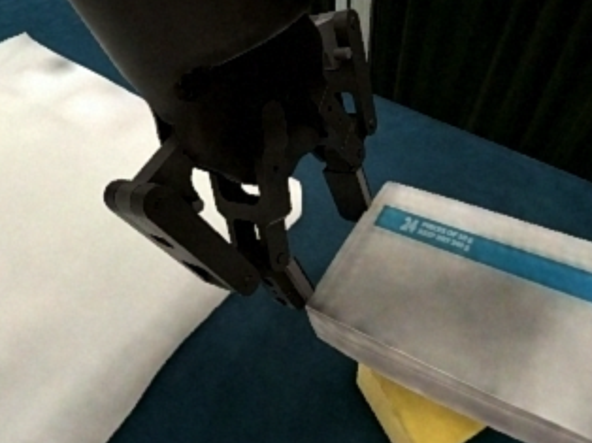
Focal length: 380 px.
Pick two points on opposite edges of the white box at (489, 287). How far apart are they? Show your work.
True size ≈ 10.3 cm
Endpoints: (452, 409), (511, 217)
Size in the image = √((511 − 452)² + (409 − 217)²) = 201 px
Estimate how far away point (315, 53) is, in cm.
15.7
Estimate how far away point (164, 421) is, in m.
0.272
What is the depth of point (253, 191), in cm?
38.5
